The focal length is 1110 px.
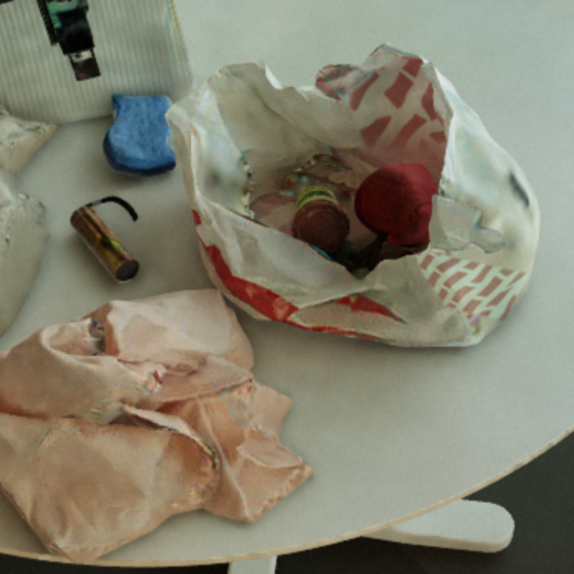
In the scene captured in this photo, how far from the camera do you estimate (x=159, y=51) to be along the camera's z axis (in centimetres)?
114.3

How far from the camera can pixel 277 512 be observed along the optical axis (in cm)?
83.1

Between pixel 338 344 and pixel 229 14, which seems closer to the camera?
pixel 338 344

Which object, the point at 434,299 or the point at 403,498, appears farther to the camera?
the point at 434,299

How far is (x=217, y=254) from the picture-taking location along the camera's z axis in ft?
3.157

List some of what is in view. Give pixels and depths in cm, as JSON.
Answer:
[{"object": "small bronze torch", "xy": [84, 214], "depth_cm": 103.2}, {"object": "blue kitchen sponge", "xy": [125, 151], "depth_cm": 109.8}, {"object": "small yellow tub", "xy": [313, 225], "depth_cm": 98.4}, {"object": "crumpled pink sheet", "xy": [135, 454], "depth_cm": 81.2}]

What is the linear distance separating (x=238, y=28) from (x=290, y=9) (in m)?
0.070

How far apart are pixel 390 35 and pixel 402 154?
0.805ft

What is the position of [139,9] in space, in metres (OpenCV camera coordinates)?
(-0.147, -0.277, 1.107)

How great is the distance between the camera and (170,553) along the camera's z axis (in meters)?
0.813

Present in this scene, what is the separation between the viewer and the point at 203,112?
3.367ft

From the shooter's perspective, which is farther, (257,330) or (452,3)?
(452,3)

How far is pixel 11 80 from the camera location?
1125 millimetres

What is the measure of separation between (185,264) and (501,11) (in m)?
0.528

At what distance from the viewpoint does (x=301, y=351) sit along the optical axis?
936 mm

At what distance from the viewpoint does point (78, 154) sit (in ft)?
3.723

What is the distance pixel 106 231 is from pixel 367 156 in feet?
0.845

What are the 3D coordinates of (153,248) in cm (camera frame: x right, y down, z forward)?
(-12.3, -3.6, 103.4)
